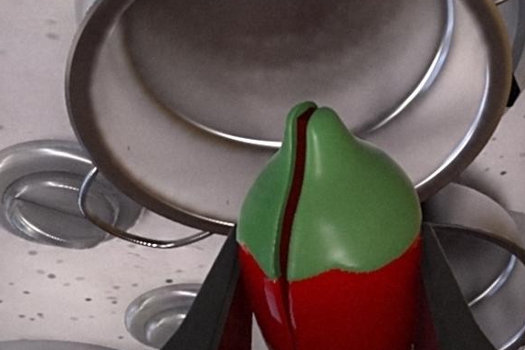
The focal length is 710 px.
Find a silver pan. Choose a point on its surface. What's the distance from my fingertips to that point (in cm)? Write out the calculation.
Where the fingertips would meet: at (337, 247), depth ~ 13.6 cm
Silver pan: at (194, 112), depth ~ 19.0 cm
Ahead = object depth - fingertip depth = 19.0 - 13.6 = 5.4 cm
Right of the fingertips ~ -3.9 cm
Down from the fingertips ~ -3.1 cm
Total distance = sqrt(ahead**2 + right**2 + down**2) = sqrt(5.4**2 + (-3.9)**2 + (-3.1)**2) = 7.3 cm
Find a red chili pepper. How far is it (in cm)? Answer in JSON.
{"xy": [312, 253], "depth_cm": 10.7}
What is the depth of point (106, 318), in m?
0.301
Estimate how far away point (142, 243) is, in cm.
19.0
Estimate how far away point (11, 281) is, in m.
0.272
